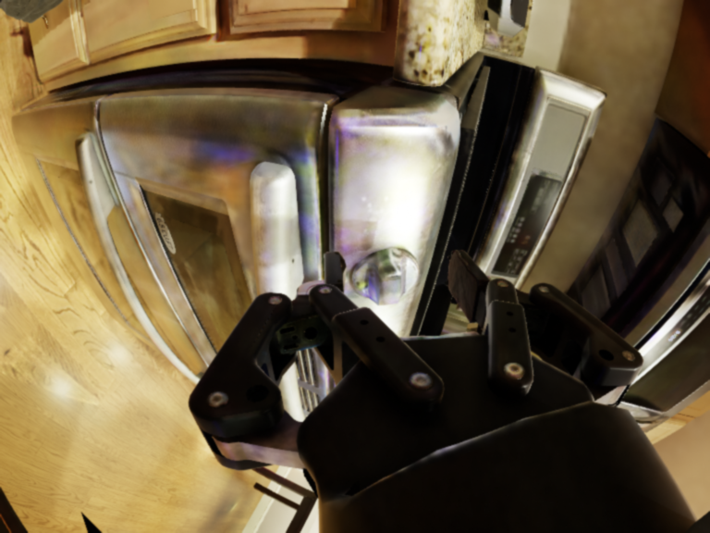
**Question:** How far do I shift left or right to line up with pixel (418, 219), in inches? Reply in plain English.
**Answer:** Probably 1 inch right.

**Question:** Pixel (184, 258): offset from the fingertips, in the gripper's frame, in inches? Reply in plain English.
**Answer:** Go 8 inches left, 3 inches down and 7 inches forward.

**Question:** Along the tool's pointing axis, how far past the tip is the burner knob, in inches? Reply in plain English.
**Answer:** 2 inches forward.

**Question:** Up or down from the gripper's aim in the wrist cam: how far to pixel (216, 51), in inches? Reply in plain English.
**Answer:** Pixel (216, 51) is 6 inches up.

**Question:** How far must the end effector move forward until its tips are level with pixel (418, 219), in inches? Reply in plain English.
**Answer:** 2 inches or so.

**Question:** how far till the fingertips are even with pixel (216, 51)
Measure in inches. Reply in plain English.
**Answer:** Pixel (216, 51): 7 inches.

